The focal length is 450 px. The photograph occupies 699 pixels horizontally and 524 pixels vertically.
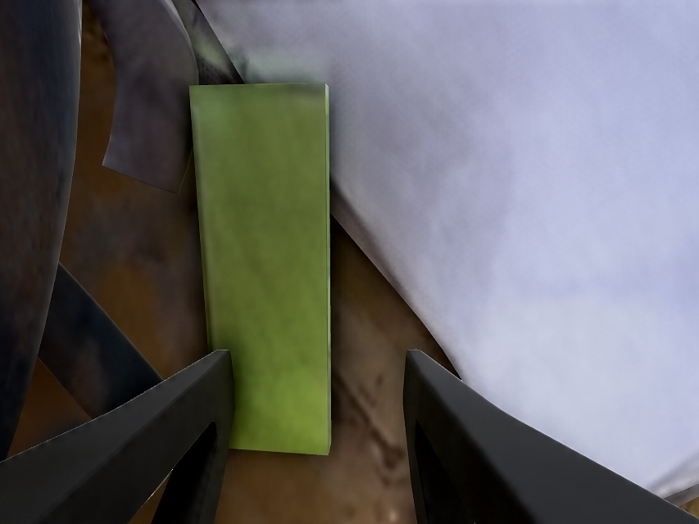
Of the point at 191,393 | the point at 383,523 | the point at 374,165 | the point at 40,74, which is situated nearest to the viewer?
the point at 40,74

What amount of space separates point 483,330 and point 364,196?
3.7 centimetres

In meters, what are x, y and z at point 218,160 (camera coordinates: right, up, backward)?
(-0.025, 0.019, -0.084)

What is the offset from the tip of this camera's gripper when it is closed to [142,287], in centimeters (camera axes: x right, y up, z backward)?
(-4.0, 1.8, -0.4)

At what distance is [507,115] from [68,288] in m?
0.09

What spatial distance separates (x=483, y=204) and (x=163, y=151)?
62 mm

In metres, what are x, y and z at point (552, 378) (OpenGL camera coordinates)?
(0.041, -0.024, -0.092)

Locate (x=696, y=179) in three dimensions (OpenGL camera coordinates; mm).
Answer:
(64, 15, -84)

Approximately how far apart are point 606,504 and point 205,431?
65 millimetres

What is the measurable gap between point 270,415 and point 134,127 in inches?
2.51

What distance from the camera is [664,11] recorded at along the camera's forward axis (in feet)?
0.26

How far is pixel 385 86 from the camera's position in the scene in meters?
0.09

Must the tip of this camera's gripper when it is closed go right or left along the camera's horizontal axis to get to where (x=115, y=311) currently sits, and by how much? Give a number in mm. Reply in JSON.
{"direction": "left", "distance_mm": 47}

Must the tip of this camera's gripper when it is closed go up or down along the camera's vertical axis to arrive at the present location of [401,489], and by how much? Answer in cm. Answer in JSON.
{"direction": "down", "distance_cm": 3.0}

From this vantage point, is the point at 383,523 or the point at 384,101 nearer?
the point at 384,101

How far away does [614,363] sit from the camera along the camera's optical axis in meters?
0.09

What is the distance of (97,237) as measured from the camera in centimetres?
9.7

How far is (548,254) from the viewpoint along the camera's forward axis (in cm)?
8.9

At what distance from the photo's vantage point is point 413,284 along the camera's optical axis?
92 mm

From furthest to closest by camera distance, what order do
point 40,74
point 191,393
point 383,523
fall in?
point 383,523, point 191,393, point 40,74

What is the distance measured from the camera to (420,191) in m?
0.09

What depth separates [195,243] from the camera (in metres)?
0.10

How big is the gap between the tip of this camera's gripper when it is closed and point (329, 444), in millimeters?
16

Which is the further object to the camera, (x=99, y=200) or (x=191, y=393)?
(x=99, y=200)

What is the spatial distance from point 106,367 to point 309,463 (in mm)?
51

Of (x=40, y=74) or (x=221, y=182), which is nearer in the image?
(x=40, y=74)

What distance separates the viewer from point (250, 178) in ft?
0.28
